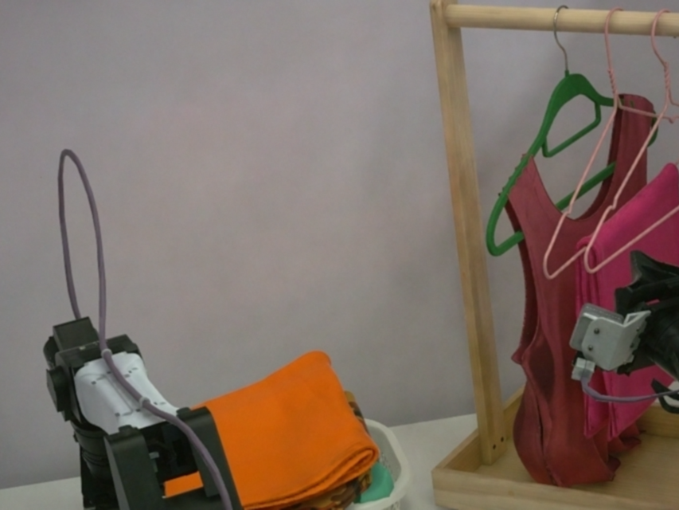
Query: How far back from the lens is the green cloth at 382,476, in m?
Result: 2.53 metres
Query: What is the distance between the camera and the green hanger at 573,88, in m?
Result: 2.51 metres
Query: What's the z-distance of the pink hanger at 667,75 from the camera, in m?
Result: 2.44 metres
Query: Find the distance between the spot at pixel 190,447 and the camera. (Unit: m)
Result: 1.94 metres
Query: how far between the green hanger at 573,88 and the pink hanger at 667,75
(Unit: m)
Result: 0.12 metres
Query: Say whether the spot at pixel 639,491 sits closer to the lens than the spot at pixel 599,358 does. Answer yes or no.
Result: no
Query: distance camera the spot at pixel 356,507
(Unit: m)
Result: 2.51 metres
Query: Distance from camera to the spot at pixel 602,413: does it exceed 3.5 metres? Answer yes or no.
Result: no
